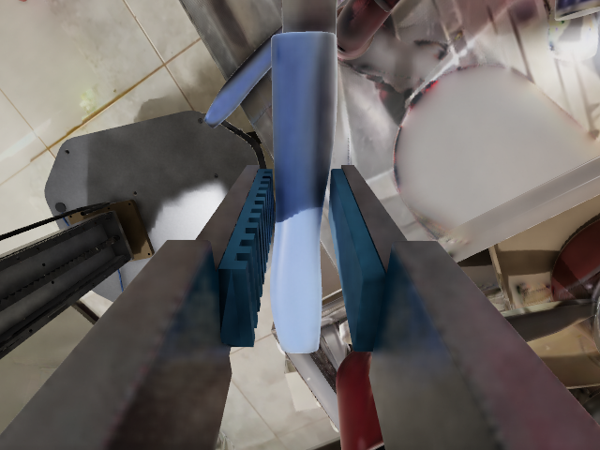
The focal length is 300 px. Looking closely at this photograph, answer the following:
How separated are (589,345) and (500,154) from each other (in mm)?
312

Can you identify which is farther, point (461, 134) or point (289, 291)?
point (461, 134)

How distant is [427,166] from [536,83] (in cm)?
11.0

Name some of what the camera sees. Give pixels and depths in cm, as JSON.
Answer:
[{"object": "blue handled utensil", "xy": [297, 203], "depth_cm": 8.3}, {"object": "saucepan", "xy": [574, 270], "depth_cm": 32.7}]

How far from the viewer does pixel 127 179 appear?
2.540 ft

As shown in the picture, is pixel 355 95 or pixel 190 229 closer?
pixel 355 95

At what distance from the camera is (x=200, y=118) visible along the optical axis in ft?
2.391

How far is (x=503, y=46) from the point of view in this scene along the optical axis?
25.2 centimetres

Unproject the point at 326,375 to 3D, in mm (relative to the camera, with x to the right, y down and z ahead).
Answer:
(41, 236, 464)

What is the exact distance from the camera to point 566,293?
0.336m

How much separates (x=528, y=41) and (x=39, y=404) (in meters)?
0.351

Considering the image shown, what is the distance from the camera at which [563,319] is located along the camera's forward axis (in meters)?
0.291

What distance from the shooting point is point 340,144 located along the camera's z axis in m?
0.277

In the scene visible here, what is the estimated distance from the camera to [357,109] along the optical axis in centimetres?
26.7

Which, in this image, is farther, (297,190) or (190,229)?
(190,229)

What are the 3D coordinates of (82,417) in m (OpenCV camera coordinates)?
(-0.014, 0.012, 0.018)

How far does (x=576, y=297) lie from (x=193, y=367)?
0.427m

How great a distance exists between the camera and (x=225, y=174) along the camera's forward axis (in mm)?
771
